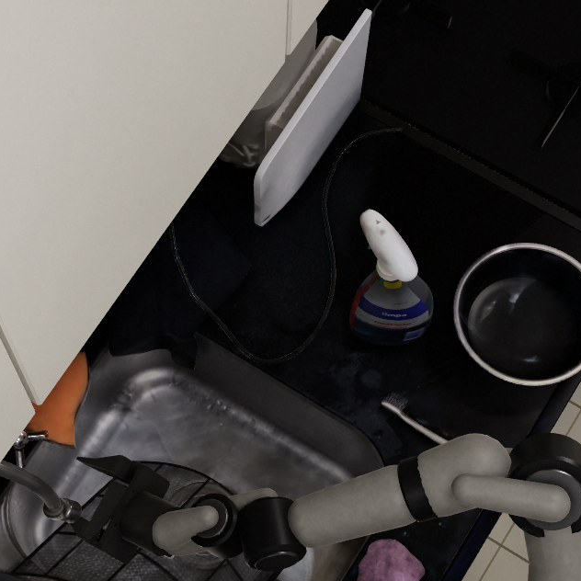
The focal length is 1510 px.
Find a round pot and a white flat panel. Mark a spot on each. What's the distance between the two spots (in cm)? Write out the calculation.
Round pot: pixel (530, 316), depth ~ 183.8 cm
White flat panel: pixel (276, 185), depth ~ 179.3 cm
Difference across the image ~ 35.0 cm
Depth difference = 183.8 - 179.3 = 4.5 cm
Straight-line distance = sqrt(difference across the image**2 + depth difference**2) = sqrt(35.0**2 + 4.5**2) = 35.3 cm
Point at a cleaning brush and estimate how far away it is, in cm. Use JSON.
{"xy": [392, 407], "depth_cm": 180.8}
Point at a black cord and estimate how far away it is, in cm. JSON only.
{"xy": [332, 265], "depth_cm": 187.6}
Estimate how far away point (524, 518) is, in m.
1.46
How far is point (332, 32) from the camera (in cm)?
201.0
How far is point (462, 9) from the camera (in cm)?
201.0
